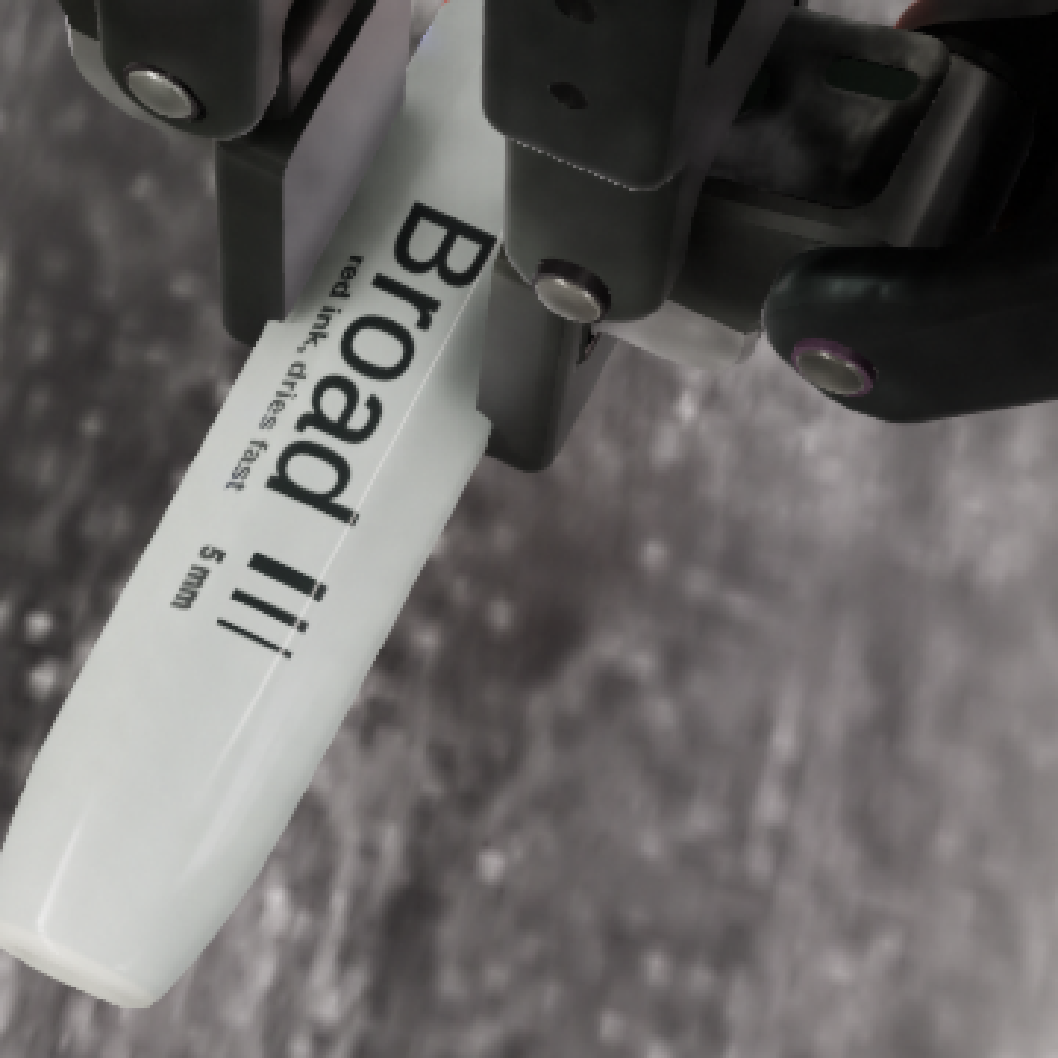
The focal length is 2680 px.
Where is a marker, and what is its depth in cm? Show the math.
Location: (380, 427)
Edges: (198, 452), (419, 571)
Apparent size = √((419 − 198)² + (571 − 452)²) = 251 px
Real size ≈ 2.0 cm
Distance from the camera = focal length × real size / apparent size = 2680 × 2.0 / 251 = 21.4 cm
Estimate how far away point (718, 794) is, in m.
0.29
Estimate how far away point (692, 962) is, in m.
0.28
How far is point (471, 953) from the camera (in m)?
0.28
